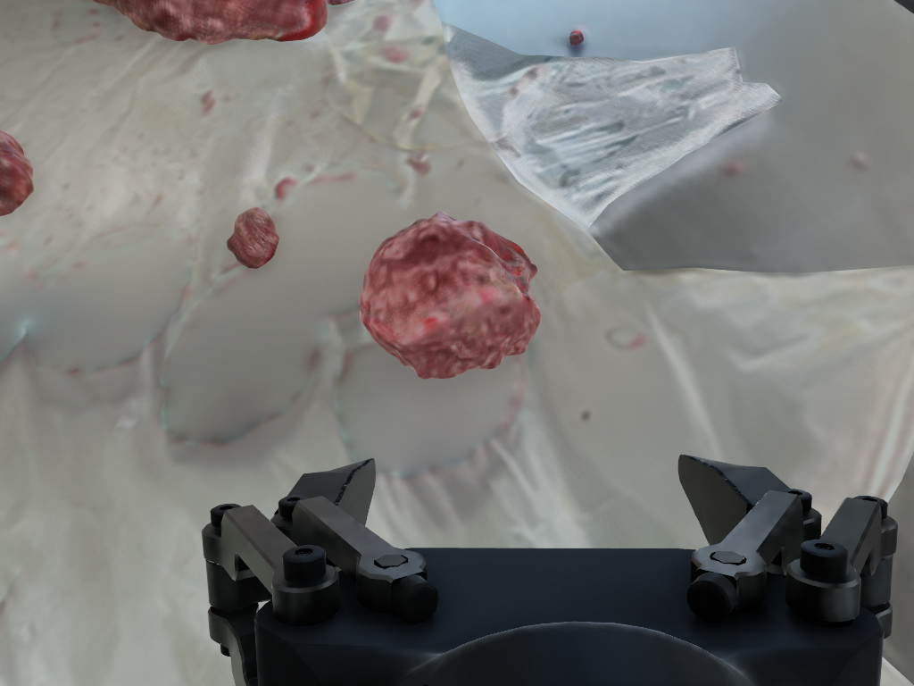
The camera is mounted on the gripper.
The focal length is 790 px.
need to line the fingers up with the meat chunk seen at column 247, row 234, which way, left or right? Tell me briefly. Left for the meat chunk seen at column 247, row 234.
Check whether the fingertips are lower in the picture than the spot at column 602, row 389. Yes.
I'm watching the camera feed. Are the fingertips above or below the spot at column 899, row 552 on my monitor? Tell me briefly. The fingertips appear above the spot at column 899, row 552 in the picture.
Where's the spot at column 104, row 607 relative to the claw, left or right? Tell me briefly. My answer: left.
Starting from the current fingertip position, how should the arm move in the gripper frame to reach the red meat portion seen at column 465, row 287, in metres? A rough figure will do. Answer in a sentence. The red meat portion seen at column 465, row 287 is 0.02 m left, 0.04 m up and 0.10 m forward.
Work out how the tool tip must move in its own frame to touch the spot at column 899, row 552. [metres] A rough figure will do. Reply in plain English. 0.14 m right, 0.05 m down and 0.06 m forward in the gripper frame.
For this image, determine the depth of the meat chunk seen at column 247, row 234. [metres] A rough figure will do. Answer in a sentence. I'd say 0.40 m.
